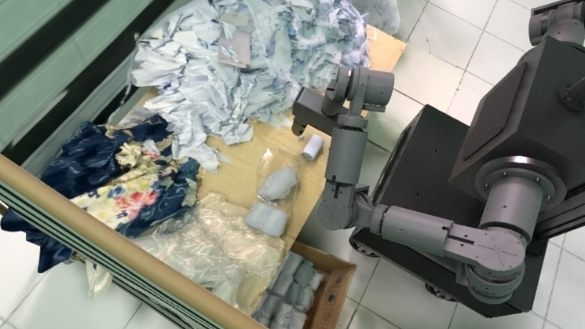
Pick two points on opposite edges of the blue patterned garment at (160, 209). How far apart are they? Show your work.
Actual span ≈ 27.5 cm
Edge pixels: (135, 238), (198, 170)
Apparent span = √((198 - 135)² + (238 - 170)²) = 93 px
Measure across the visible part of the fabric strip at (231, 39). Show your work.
Actual span ≈ 9.7 cm
Edge pixels: (219, 39), (249, 40)
Apparent span = √((249 - 219)² + (40 - 39)²) = 30 px
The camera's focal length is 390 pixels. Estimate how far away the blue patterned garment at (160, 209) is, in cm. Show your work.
Distance = focal length × actual span / apparent span = 390 × 27.5 / 93 = 115.3 cm
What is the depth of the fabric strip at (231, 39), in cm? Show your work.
Distance = focal length × actual span / apparent span = 390 × 9.7 / 30 = 126.1 cm
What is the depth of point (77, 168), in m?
1.086
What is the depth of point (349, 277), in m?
1.294
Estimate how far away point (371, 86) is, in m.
0.746
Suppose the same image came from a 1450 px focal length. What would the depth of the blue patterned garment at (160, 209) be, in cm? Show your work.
Distance = focal length × actual span / apparent span = 1450 × 27.5 / 93 = 428.8 cm
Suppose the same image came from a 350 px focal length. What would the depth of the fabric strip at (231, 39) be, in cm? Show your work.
Distance = focal length × actual span / apparent span = 350 × 9.7 / 30 = 113.2 cm
